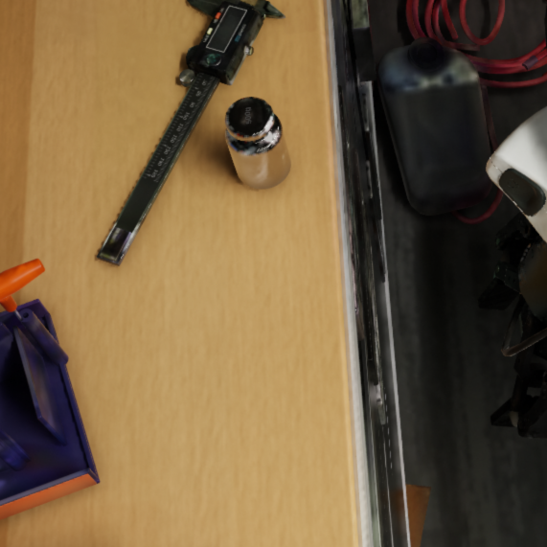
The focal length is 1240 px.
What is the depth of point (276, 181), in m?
0.834
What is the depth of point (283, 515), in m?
0.743
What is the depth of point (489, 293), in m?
0.869
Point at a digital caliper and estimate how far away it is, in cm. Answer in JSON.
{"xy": [212, 58], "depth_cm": 87.0}
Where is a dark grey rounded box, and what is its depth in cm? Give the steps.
Position in the image: (447, 104)
Endpoints: (390, 136), (484, 111)
Apparent size = √((484 − 390)² + (136 − 111)²) = 97 px
True size ≈ 14.8 cm
Distance = focal length × true size ÷ apparent size = 1240 × 14.8 ÷ 97 = 189.2 cm
